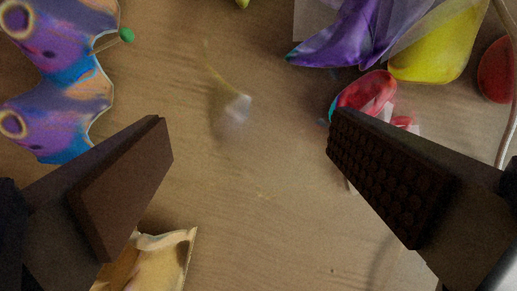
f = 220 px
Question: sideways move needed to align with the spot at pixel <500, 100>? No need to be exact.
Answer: right 0.18 meters

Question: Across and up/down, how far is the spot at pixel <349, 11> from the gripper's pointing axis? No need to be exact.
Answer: right 0.06 meters and up 0.05 meters

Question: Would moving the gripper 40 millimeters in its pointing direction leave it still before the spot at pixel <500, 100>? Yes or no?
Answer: yes

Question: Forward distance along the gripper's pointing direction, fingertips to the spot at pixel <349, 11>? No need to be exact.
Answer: approximately 0.05 meters

